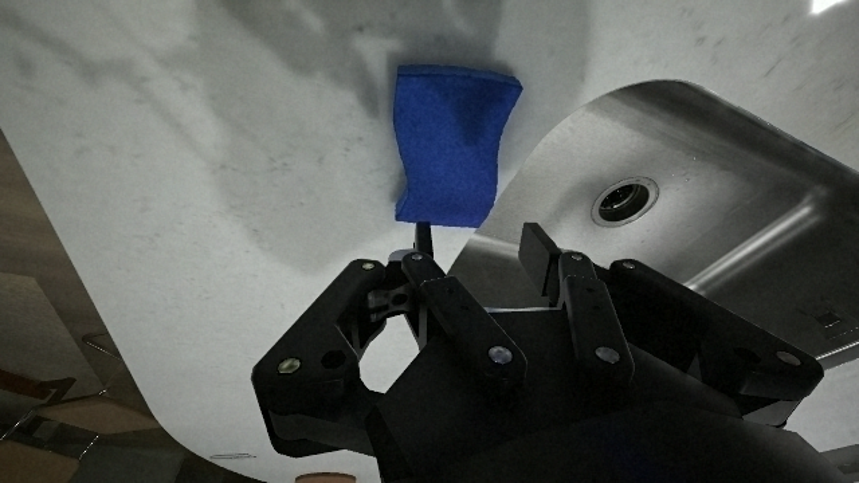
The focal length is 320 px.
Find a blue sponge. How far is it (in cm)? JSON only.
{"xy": [459, 191], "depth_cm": 23.4}
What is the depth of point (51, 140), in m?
0.22
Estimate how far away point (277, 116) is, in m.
0.21
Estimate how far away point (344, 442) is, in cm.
7.3
